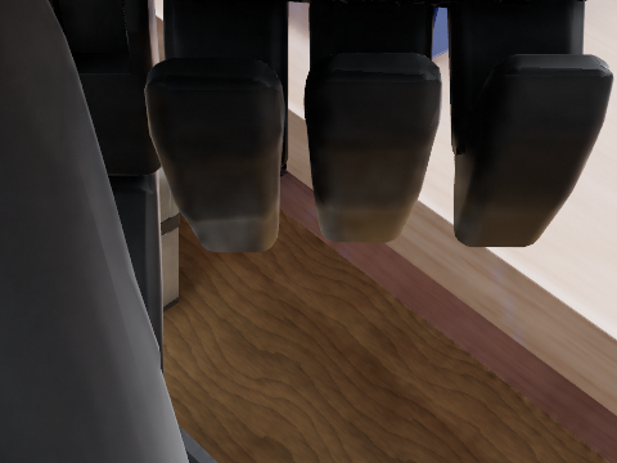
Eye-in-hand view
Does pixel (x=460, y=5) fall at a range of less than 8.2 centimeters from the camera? no
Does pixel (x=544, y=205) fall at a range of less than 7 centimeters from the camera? no
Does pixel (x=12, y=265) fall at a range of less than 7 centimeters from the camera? yes
